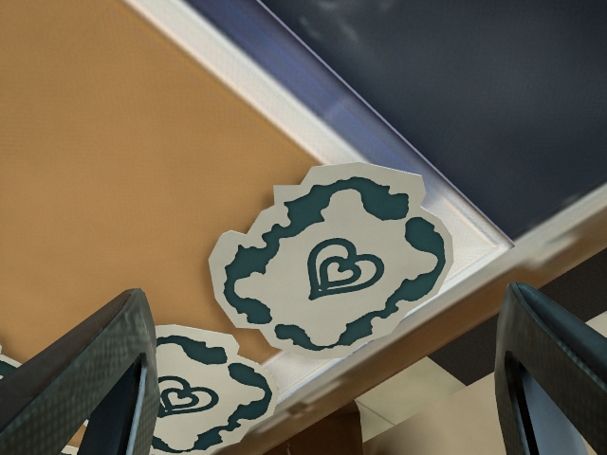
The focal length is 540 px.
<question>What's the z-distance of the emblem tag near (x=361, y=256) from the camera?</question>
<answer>0.131 m from the camera.</answer>
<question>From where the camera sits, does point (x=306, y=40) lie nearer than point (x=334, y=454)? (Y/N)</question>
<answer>Y</answer>
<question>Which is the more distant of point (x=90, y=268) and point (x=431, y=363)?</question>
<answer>Probably point (x=431, y=363).</answer>
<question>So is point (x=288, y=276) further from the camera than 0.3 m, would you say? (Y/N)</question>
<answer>N</answer>
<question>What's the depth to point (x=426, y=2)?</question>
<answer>Approximately 0.101 m.</answer>
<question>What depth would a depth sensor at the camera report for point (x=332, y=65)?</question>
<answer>Close to 0.108 m.</answer>
